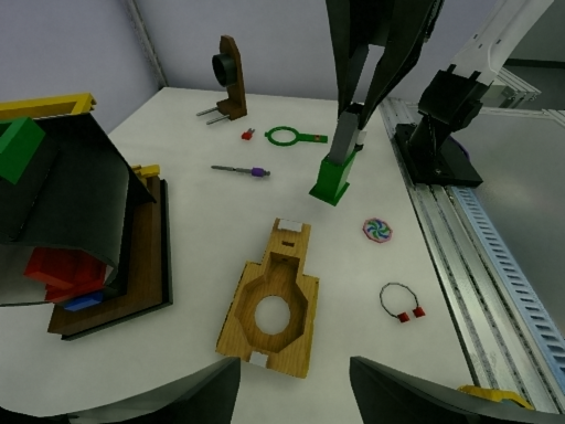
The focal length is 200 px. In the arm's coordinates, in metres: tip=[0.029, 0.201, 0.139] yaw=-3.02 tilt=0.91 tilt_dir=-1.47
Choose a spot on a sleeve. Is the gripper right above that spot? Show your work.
Sleeve: pixel (333, 183)
Where the gripper would land: (285, 357)
Offset right in the image ~ 0.068 m
Offset up in the image ~ 0.191 m
Image right, in the arm's axes = (cos(yaw), sin(yaw)) = (cos(-3.02), sin(-3.02)) = (-0.993, -0.121)
Image up, in the arm's axes = (-sin(yaw), cos(yaw)) = (0.121, -0.993)
Move = offset right * image right + offset up * image up = 0.068 * (-0.993, -0.121) + 0.191 * (0.121, -0.993) = (-0.044, -0.198) m
Target = tip + move = (0.029, 0.201) + (-0.044, -0.198) = (-0.015, 0.003) m
Length of the move = sqrt((-0.044)**2 + (-0.198)**2) = 0.203 m
Lined up (within 0.02 m)? 0.203 >= 0.02, so no
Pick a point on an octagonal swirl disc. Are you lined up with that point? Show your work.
Octagonal swirl disc: pixel (382, 231)
Where the gripper would land: (285, 357)
Offset right in the image ~ 0.168 m
Offset up in the image ~ 0.173 m
Image right, in the arm's axes = (cos(yaw), sin(yaw)) = (cos(-3.02), sin(-3.02)) = (-0.993, -0.121)
Image up, in the arm's axes = (-sin(yaw), cos(yaw)) = (0.121, -0.993)
Move = offset right * image right + offset up * image up = 0.168 * (-0.993, -0.121) + 0.173 * (0.121, -0.993) = (-0.146, -0.192) m
Target = tip + move = (0.029, 0.201) + (-0.146, -0.192) = (-0.117, 0.009) m
Length of the move = sqrt((-0.146)**2 + (-0.192)**2) = 0.241 m
Lined up (within 0.02 m)? 0.241 >= 0.02, so no
